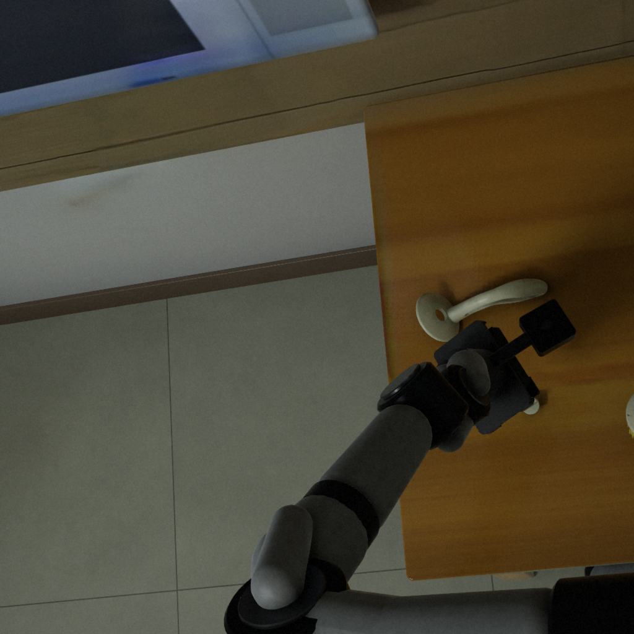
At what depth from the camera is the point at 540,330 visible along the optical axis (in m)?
1.076

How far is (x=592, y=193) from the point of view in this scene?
4.371 ft

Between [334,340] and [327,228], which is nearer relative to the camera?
[327,228]

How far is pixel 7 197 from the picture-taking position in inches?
69.88

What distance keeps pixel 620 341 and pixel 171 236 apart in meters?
0.956

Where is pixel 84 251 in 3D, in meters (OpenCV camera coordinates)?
(-0.426, -0.121, 2.025)

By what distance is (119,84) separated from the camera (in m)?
1.185

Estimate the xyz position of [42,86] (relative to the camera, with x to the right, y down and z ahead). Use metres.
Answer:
(-0.293, -0.246, 1.177)

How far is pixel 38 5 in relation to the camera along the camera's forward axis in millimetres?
1036

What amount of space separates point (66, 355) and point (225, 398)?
37.3 cm

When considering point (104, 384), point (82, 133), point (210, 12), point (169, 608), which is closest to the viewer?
point (210, 12)

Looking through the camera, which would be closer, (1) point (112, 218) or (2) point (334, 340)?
(1) point (112, 218)

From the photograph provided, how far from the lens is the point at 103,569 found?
2.168 metres

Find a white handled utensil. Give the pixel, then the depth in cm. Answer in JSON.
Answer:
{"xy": [522, 294], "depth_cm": 128.7}

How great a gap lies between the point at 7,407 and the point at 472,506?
1339 millimetres

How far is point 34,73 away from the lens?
45.31 inches

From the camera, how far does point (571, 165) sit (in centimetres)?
134.9

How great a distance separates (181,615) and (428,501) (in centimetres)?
97.1
